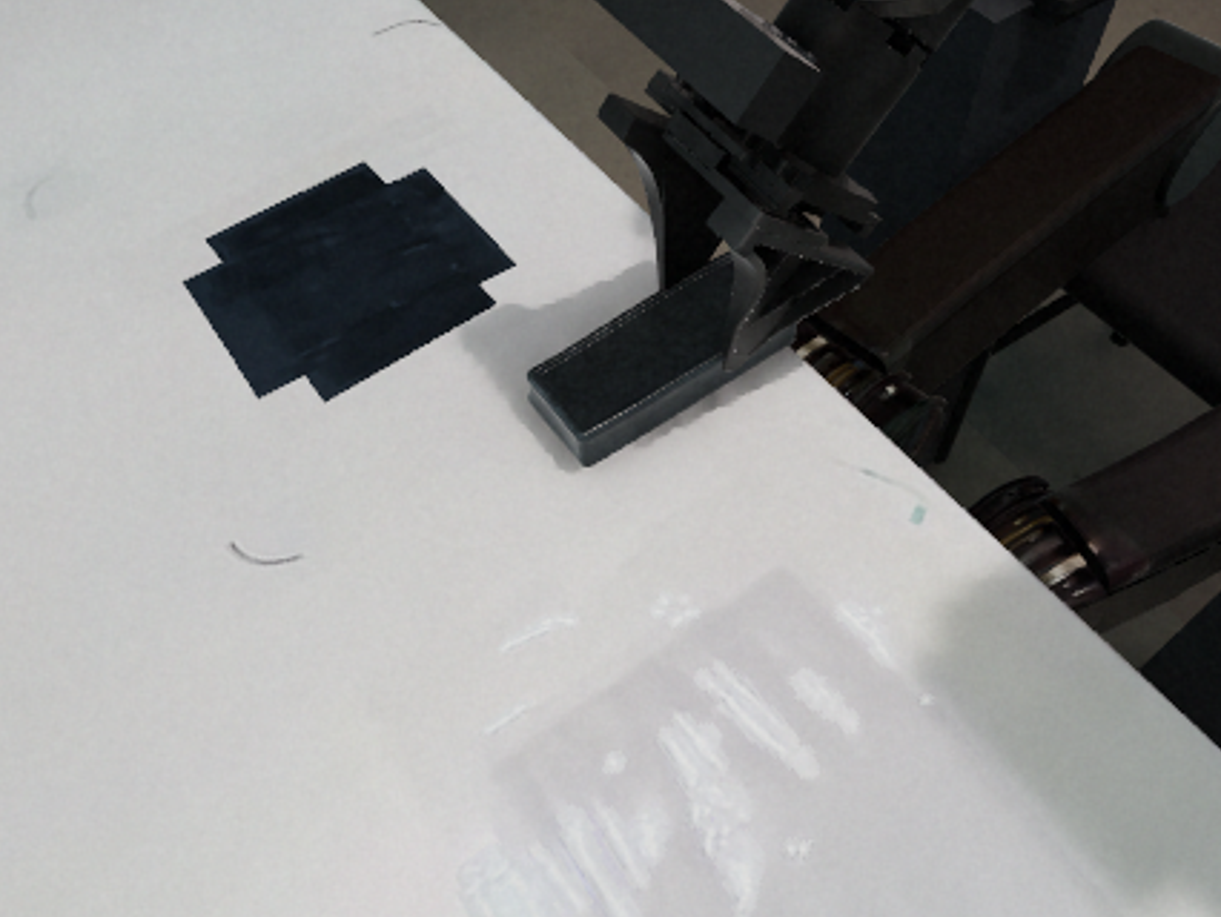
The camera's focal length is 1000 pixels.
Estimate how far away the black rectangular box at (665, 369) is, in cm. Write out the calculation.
Actual span ≈ 5.5 cm
Edges: (629, 309), (688, 406)
Span in the image = √((688 - 629)² + (406 - 309)²) = 114 px
Distance from the camera = focal length × actual span / span in the image = 1000 × 5.5 / 114 = 48.2 cm
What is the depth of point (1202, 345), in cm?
85.5
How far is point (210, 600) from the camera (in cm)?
44.1
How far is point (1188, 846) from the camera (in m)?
0.359
